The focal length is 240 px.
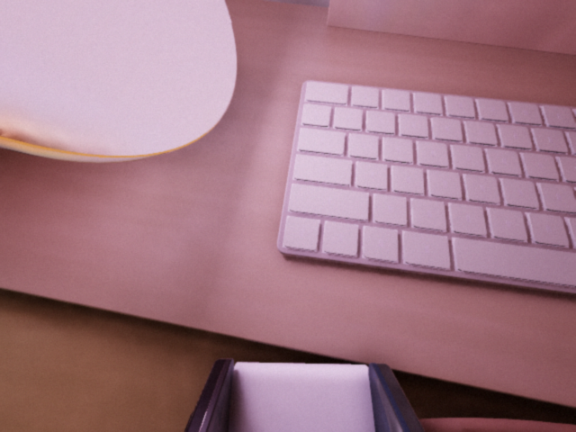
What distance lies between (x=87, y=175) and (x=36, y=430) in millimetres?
120

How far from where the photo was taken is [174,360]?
11.3 cm

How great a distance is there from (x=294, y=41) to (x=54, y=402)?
25.8 centimetres

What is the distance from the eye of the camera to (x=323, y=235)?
114mm

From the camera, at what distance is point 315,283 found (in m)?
0.110

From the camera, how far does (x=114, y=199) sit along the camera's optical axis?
0.127m

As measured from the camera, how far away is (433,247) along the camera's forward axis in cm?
11.1

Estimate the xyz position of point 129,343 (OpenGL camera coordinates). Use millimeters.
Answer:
(-78, -63, -116)

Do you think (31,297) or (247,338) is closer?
(247,338)

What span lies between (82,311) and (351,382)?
135 mm

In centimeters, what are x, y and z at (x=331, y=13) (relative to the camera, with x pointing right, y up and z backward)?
(3.4, 15.8, -18.4)

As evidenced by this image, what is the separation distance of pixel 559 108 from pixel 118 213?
10.24 inches

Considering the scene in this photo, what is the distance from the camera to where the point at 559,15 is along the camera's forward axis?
0.161 meters

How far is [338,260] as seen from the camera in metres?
0.110

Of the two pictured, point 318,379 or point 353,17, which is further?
point 353,17

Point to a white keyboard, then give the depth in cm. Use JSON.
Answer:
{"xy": [441, 177], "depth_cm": 12.4}

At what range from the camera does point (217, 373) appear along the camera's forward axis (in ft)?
0.257

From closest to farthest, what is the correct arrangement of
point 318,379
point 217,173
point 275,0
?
point 318,379
point 217,173
point 275,0
